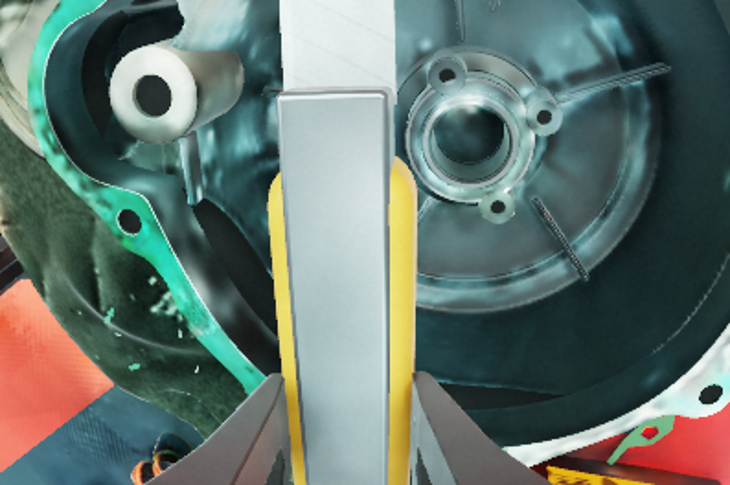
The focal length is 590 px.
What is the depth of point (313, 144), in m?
0.088
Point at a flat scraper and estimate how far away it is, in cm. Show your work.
Location: (331, 372)
Opposite edges: (279, 169), (410, 169)
Size in pixels = 410 - 279 = 131 px
True size: about 2.2 cm
Depth = focal length * true size / size in pixels = 590 * 2.2 / 131 = 9.9 cm
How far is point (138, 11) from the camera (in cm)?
14.2
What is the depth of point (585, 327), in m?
0.166
